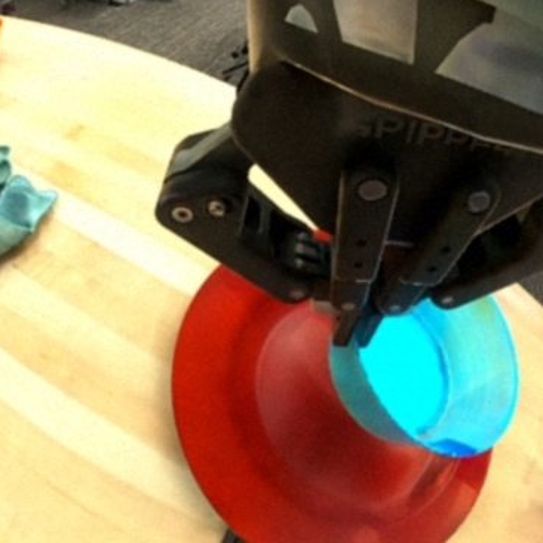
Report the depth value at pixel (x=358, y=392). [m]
roughly 0.157 metres
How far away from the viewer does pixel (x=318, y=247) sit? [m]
roughly 0.123 metres
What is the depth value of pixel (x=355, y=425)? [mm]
roughly 236 millimetres
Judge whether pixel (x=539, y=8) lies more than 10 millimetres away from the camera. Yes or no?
yes
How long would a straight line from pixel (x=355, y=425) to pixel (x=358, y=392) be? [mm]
roughly 96 millimetres
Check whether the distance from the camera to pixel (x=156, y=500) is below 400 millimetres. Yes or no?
yes
